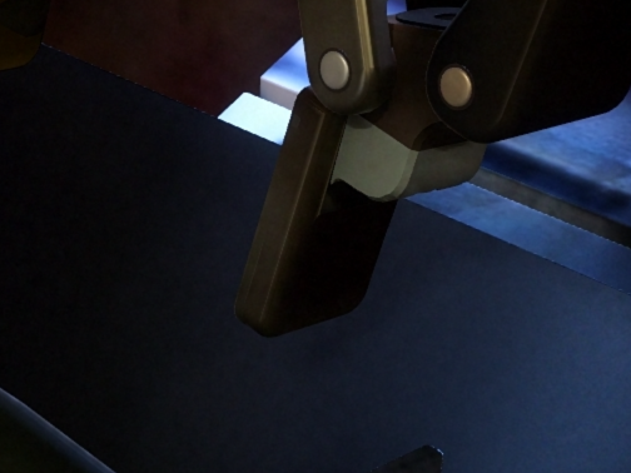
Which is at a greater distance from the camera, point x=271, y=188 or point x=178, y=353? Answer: point x=178, y=353
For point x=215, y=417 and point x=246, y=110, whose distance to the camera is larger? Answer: point x=246, y=110
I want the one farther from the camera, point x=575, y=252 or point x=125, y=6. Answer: point x=125, y=6
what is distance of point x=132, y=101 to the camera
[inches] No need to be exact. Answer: 23
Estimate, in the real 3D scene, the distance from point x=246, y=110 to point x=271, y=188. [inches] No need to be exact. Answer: 31
